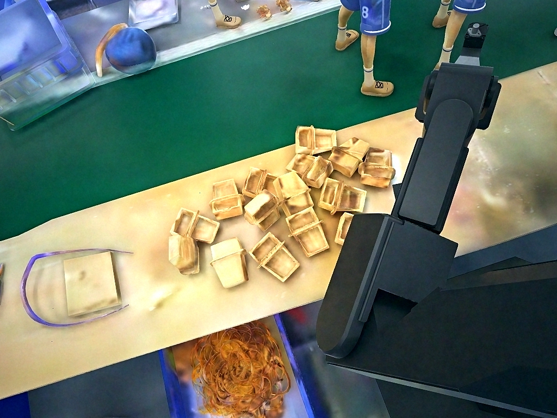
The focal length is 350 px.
camera depth of the doll legs at (x=460, y=14): 70.5 cm
camera-to-pixel (x=255, y=382) distance: 109.1 cm
est. distance the doll legs at (x=460, y=14) to the tan hollow box at (x=322, y=140): 37.2 cm
the tan hollow box at (x=322, y=140) distance from viewpoint: 77.0 cm
pixel (x=355, y=154) to pixel (x=63, y=138) straight line: 74.5 cm
